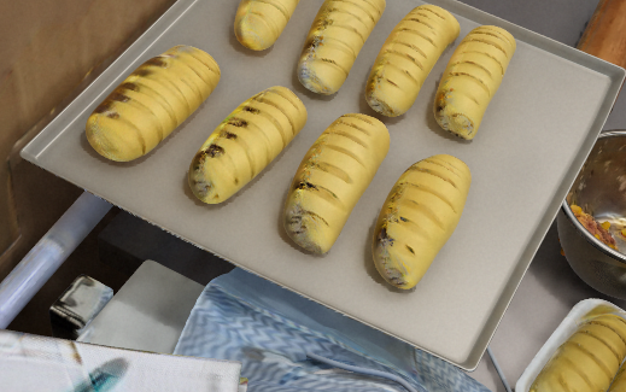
Q1. In this image, which is closer: the spot at 496,316 or the spot at 603,25?
a: the spot at 496,316
b: the spot at 603,25
A1. a

Q2. I want to know how far the spot at 151,141 is from the camera.
a: 150.8 centimetres
b: 84.2 centimetres
A2. b

Q3. Find the distance between the spot at 622,97 and the camera.
a: 1101.0 centimetres
b: 523.4 centimetres
c: 118.3 centimetres
d: 248.8 centimetres
A3. c

